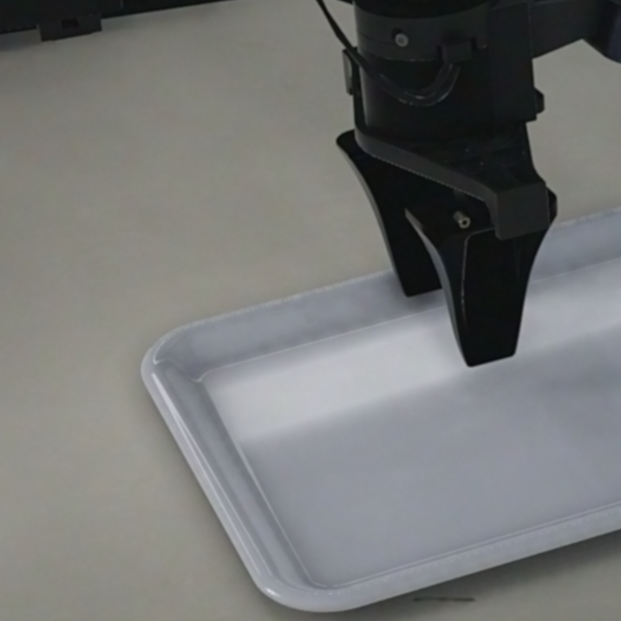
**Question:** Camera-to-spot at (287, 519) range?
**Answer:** 116.6 centimeters.

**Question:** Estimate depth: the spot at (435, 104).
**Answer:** 116.6 centimeters.

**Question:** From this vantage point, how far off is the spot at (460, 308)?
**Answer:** 118.9 centimeters.

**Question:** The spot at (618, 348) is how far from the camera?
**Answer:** 123.9 centimeters.

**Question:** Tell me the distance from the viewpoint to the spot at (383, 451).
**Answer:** 119.5 centimeters.

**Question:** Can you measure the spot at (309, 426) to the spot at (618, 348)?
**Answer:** 13.1 centimeters.

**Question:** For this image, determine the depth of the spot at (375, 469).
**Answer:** 118.6 centimeters.

